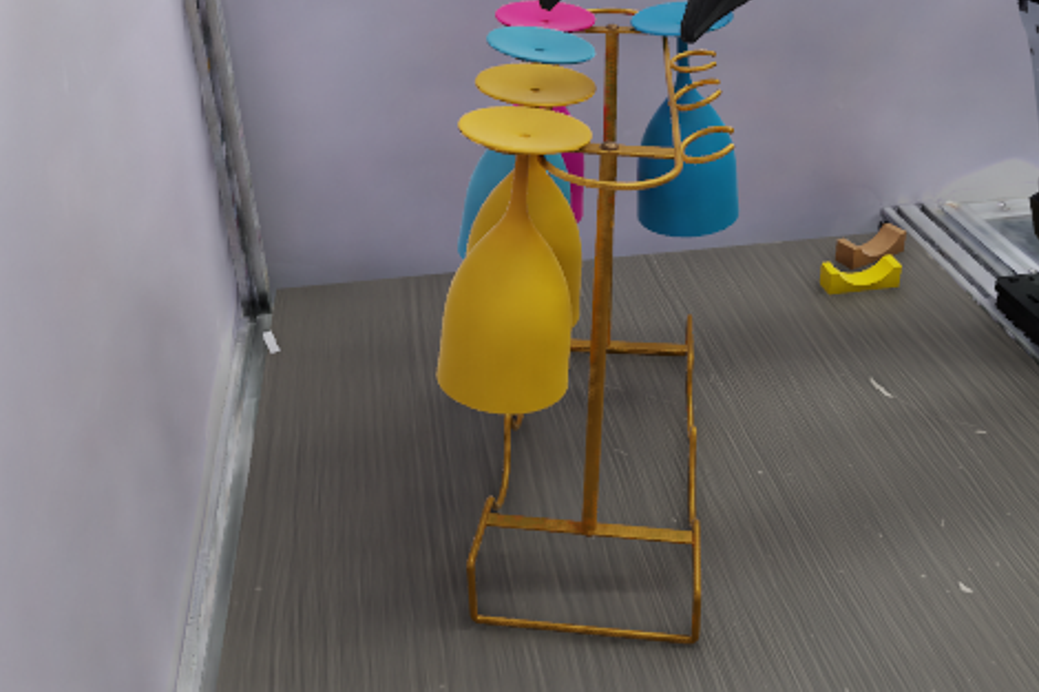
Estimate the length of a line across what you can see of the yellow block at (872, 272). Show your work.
Actual span ≈ 8.2 cm
Endpoints: (820, 280), (901, 269)
Span in pixels = √((901 − 820)² + (280 − 269)²) = 82 px
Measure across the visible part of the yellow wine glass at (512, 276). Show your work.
Actual span ≈ 18.2 cm
Endpoints: (500, 413), (527, 106)
Span in pixels = √((527 − 500)² + (413 − 106)²) = 308 px
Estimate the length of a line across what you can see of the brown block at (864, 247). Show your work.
Actual span ≈ 8.3 cm
Endpoints: (836, 257), (906, 234)
Span in pixels = √((906 − 836)² + (257 − 234)²) = 74 px
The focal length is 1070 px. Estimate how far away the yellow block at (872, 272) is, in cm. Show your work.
Distance = focal length × actual span ÷ span in pixels = 1070 × 8.2 ÷ 82 = 107.0 cm
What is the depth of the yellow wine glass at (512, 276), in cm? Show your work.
Distance = focal length × actual span ÷ span in pixels = 1070 × 18.2 ÷ 308 = 63.2 cm
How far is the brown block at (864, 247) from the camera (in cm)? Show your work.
Distance = focal length × actual span ÷ span in pixels = 1070 × 8.3 ÷ 74 = 120.0 cm
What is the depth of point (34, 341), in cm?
52.2
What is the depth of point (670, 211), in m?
0.84
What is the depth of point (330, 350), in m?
1.04
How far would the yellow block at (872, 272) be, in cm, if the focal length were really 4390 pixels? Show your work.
Distance = focal length × actual span ÷ span in pixels = 4390 × 8.2 ÷ 82 = 439.0 cm
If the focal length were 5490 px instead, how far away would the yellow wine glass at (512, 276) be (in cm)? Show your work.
Distance = focal length × actual span ÷ span in pixels = 5490 × 18.2 ÷ 308 = 324.4 cm
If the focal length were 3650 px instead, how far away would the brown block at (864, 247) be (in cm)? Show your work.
Distance = focal length × actual span ÷ span in pixels = 3650 × 8.3 ÷ 74 = 409.4 cm
